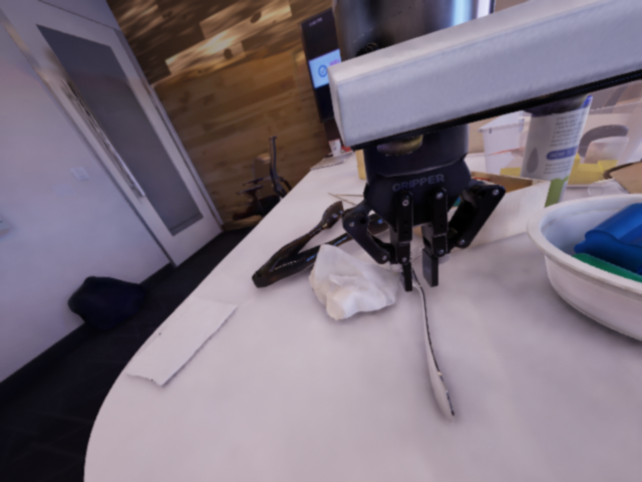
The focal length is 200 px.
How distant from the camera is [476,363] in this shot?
0.504ft

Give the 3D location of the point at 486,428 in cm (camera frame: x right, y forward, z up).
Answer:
(10.0, 12.3, -11.3)

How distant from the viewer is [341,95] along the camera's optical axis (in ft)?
0.21

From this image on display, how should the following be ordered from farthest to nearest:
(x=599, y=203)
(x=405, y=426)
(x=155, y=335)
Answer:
(x=155, y=335)
(x=599, y=203)
(x=405, y=426)

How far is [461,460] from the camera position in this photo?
11.4 centimetres

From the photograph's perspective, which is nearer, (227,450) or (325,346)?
(227,450)

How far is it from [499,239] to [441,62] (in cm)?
29.5

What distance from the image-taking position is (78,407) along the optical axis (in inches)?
42.73

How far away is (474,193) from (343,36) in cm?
14.5

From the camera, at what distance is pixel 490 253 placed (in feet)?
0.82

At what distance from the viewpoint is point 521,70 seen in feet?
0.21

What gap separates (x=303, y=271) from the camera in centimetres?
32.0

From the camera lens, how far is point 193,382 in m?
0.20

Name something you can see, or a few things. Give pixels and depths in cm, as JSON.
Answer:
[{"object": "napkin", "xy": [340, 287], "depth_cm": 22.3}, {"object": "chair", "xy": [256, 205], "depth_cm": 186.8}]

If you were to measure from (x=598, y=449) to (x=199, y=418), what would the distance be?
258 millimetres

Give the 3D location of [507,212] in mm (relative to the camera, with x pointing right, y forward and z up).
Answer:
(231, 252, 36)

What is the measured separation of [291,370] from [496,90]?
221 mm

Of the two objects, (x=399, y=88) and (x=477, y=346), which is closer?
(x=399, y=88)
